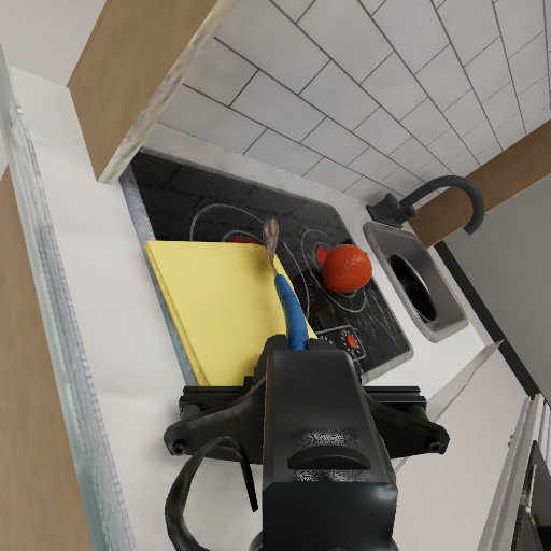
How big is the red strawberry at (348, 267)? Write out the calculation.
Actual span ≈ 4.0 cm
Edges: (322, 267), (372, 267)
Apparent span = 372 - 322 = 50 px
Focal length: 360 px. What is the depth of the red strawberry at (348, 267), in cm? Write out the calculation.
Distance from the camera = focal length · actual span / apparent span = 360 · 4.0 / 50 = 28.8 cm
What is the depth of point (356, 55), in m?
0.289
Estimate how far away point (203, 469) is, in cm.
15.5
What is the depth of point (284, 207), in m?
0.335
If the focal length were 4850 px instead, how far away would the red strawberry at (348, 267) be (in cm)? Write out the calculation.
Distance from the camera = focal length · actual span / apparent span = 4850 · 4.0 / 50 = 388.0 cm
